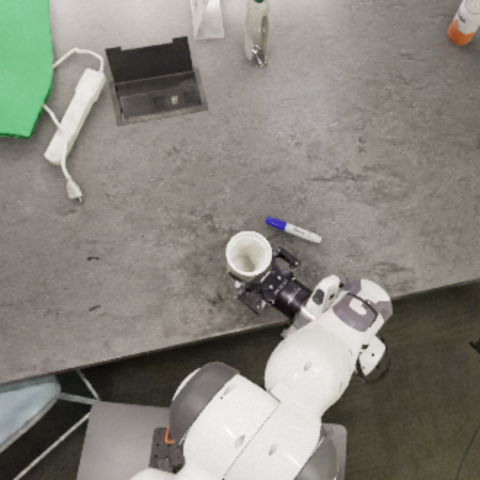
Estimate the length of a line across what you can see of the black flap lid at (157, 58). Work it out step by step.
Actual size ≈ 20.0 cm
Endpoints: (109, 66), (190, 53)
Apparent size = sqrt((190 - 109)^2 + (66 - 53)^2) = 82 px
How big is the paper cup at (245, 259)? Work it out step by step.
Actual size ≈ 9.5 cm
Endpoints: (237, 276), (258, 233)
Apparent size = sqrt((258 - 237)^2 + (276 - 233)^2) = 48 px
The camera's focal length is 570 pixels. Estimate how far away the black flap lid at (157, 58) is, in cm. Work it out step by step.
Distance from the camera = focal length * actual size / apparent size = 570 * 20.0 / 82 = 139.0 cm
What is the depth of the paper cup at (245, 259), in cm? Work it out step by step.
Distance from the camera = focal length * actual size / apparent size = 570 * 9.5 / 48 = 112.8 cm
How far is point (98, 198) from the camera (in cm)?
134.1
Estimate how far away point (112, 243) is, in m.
1.31
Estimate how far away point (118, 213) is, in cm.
133.5
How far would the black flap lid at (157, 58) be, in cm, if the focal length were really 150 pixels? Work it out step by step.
Distance from the camera = focal length * actual size / apparent size = 150 * 20.0 / 82 = 36.6 cm
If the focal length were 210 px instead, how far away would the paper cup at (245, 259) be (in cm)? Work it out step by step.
Distance from the camera = focal length * actual size / apparent size = 210 * 9.5 / 48 = 41.6 cm
